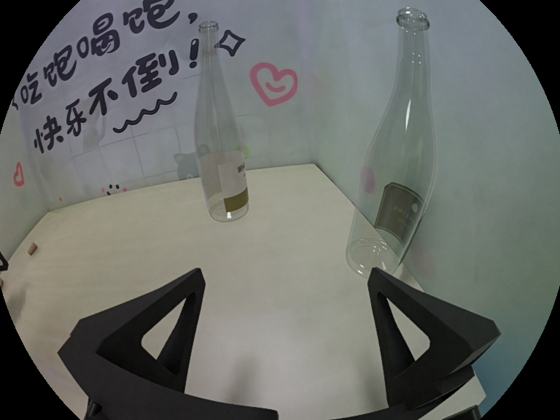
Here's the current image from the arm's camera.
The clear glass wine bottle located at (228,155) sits 26 centimetres from the camera.
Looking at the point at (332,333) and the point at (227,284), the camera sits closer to the point at (332,333).
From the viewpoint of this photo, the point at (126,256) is 25 centimetres away.
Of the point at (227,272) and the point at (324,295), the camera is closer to the point at (324,295).
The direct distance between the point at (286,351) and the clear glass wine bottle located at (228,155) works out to 25 centimetres.
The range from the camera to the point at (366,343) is 15 centimetres.
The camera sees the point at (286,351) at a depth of 15 centimetres.
